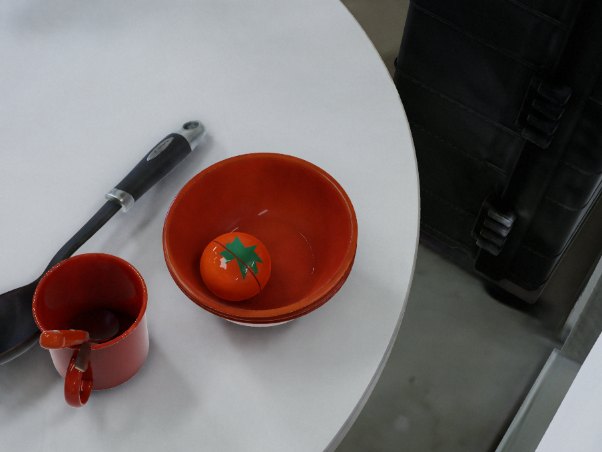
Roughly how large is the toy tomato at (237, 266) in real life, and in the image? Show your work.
Physical span ≈ 5.9 cm
Edge pixels: (199, 266), (271, 266)
Apparent span = 271 - 199 = 72 px
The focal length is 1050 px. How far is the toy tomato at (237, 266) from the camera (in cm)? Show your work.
Depth = focal length × physical span / apparent span = 1050 × 5.9 / 72 = 86.0 cm
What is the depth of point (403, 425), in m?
1.662
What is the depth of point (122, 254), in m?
0.938
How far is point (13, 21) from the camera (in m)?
1.084
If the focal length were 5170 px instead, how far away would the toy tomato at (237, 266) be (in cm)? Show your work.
Depth = focal length × physical span / apparent span = 5170 × 5.9 / 72 = 423.7 cm
